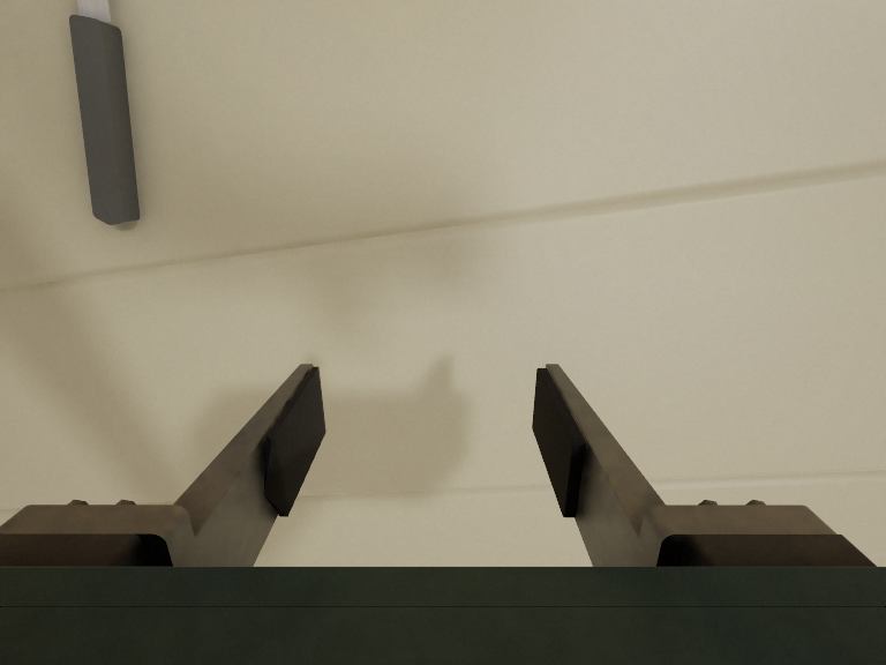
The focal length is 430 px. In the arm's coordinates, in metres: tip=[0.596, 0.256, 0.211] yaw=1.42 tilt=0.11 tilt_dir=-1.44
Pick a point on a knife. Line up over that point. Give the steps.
Knife: at (104, 164)
Going straight down, the gripper lands at: (456, 295)
Error right in the image ≈ -0.187 m
Error up in the image ≈ 0.070 m
Image right, in the arm's axes = (cos(yaw), sin(yaw)) = (cos(1.42), sin(1.42)) = (0.150, 0.989)
Image up, in the arm's axes = (-sin(yaw), cos(yaw)) = (-0.989, 0.150)
Move = error right · image right + error up · image up = -0.187 · (0.150, 0.989) + 0.070 · (-0.989, 0.150) = (-0.097, -0.174) m
Goal = tip + move = (0.596, 0.256) + (-0.097, -0.174) = (0.499, 0.082) m
Length of the move = √((-0.097)² + (-0.174)²) = 0.199 m
Already lined up (within 0.02 m)? 0.199 ≥ 0.02, so no
